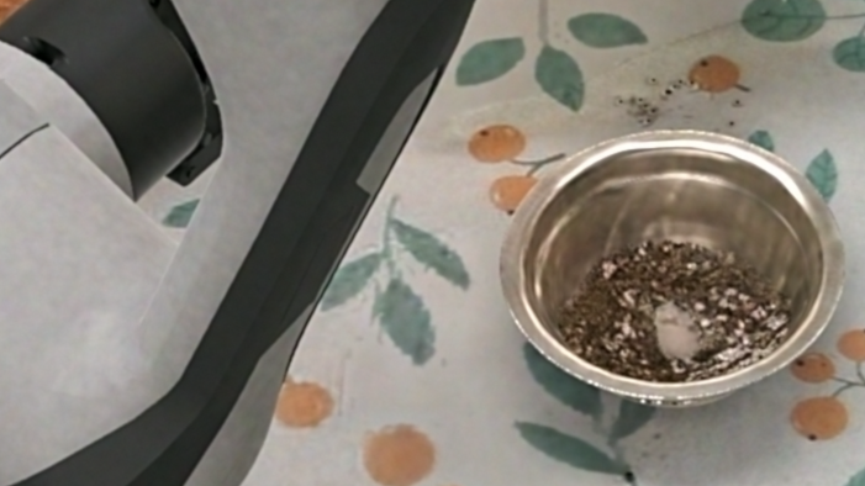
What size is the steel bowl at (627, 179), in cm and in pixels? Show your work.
True size ≈ 13.4 cm
Edge pixels: (524, 334), (821, 195)
Size in pixels = √((821 − 524)² + (334 − 195)²) = 328 px
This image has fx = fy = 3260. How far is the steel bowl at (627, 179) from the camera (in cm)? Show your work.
Depth = focal length × true size / size in pixels = 3260 × 13.4 / 328 = 133.2 cm
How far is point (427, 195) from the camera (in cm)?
136.6
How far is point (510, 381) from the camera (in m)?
1.304
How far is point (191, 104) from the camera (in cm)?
108.7
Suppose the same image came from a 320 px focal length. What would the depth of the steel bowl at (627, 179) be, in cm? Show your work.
Depth = focal length × true size / size in pixels = 320 × 13.4 / 328 = 13.1 cm
